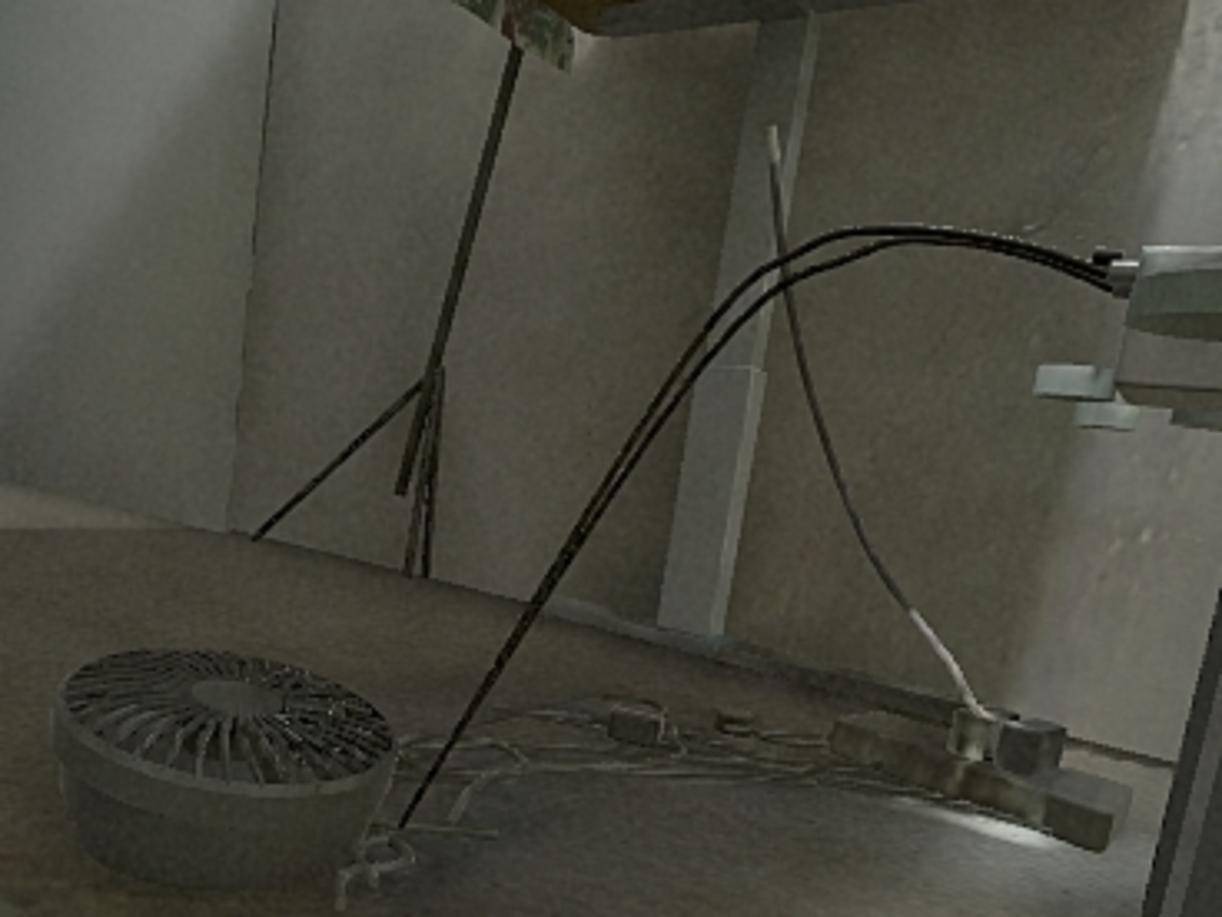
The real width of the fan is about 7.2 inches.
